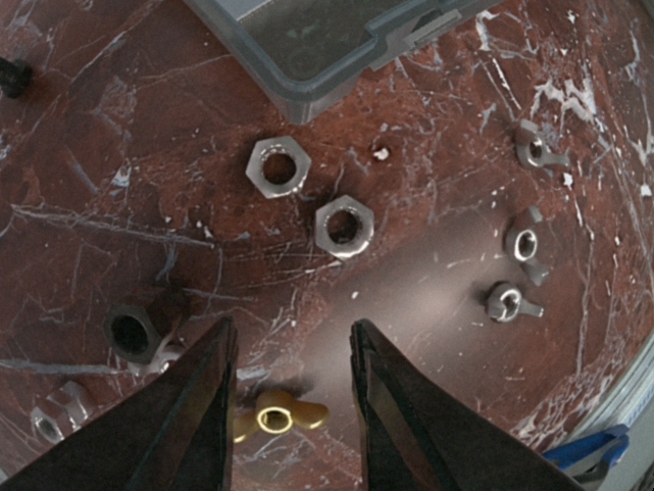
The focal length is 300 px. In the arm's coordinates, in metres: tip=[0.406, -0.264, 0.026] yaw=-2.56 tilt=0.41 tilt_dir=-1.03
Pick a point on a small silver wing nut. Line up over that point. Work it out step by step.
Small silver wing nut: at (531, 216)
Spot straight below the gripper: (295, 295)
Error right in the image ≈ 0.112 m
Error up in the image ≈ 0.036 m
Image right, in the arm's axes = (cos(yaw), sin(yaw)) = (cos(-2.56), sin(-2.56)) = (-0.836, -0.549)
Image up, in the arm's axes = (-sin(yaw), cos(yaw)) = (0.549, -0.836)
Move = error right × image right + error up × image up = 0.112 × (-0.836, -0.549) + 0.036 × (0.549, -0.836) = (-0.074, -0.092) m
New position = tip + move = (0.406, -0.264) + (-0.074, -0.092) = (0.332, -0.356) m
Length of the move = √((-0.074)² + (-0.092)²) = 0.118 m
Lined up already (within 0.02 m)? 0.118 ≥ 0.02, so no
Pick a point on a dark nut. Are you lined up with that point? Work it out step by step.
Dark nut: at (155, 315)
Spot straight below the gripper: (295, 295)
Error right in the image ≈ -0.050 m
Error up in the image ≈ 0.001 m
Image right, in the arm's axes = (cos(yaw), sin(yaw)) = (cos(-2.56), sin(-2.56)) = (-0.836, -0.549)
Image up, in the arm's axes = (-sin(yaw), cos(yaw)) = (0.549, -0.836)
Move = error right × image right + error up × image up = -0.050 × (-0.836, -0.549) + 0.001 × (0.549, -0.836) = (0.042, 0.027) m
New position = tip + move = (0.406, -0.264) + (0.042, 0.027) = (0.448, -0.237) m
Length of the move = √(0.042² + 0.027²) = 0.050 m
Lined up (within 0.02 m)? 0.050 ≥ 0.02, so no
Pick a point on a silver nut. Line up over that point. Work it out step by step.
Silver nut: at (350, 250)
Spot straight below the gripper: (295, 295)
Error right in the image ≈ 0.021 m
Error up in the image ≈ 0.022 m
Image right, in the arm's axes = (cos(yaw), sin(yaw)) = (cos(-2.56), sin(-2.56)) = (-0.836, -0.549)
Image up, in the arm's axes = (-sin(yaw), cos(yaw)) = (0.549, -0.836)
Move = error right × image right + error up × image up = 0.021 × (-0.836, -0.549) + 0.022 × (0.549, -0.836) = (-0.005, -0.030) m
New position = tip + move = (0.406, -0.264) + (-0.005, -0.030) = (0.401, -0.294) m
Length of the move = √((-0.005)² + (-0.030)²) = 0.030 m
Lined up already (within 0.02 m)? 0.030 ≥ 0.02, so no
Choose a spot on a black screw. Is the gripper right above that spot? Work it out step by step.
Black screw: at (17, 74)
Spot straight below the gripper: (295, 295)
Error right in the image ≈ -0.171 m
Error up in the image ≈ 0.123 m
Image right, in the arm's axes = (cos(yaw), sin(yaw)) = (cos(-2.56), sin(-2.56)) = (-0.836, -0.549)
Image up, in the arm's axes = (-sin(yaw), cos(yaw)) = (0.549, -0.836)
Move = error right × image right + error up × image up = -0.171 × (-0.836, -0.549) + 0.123 × (0.549, -0.836) = (0.210, -0.009) m
New position = tip + move = (0.406, -0.264) + (0.210, -0.009) = (0.616, -0.273) m
Length of the move = √(0.210² + (-0.009)²) = 0.210 m
Lined up (within 0.02 m)? 0.210 ≥ 0.02, so no
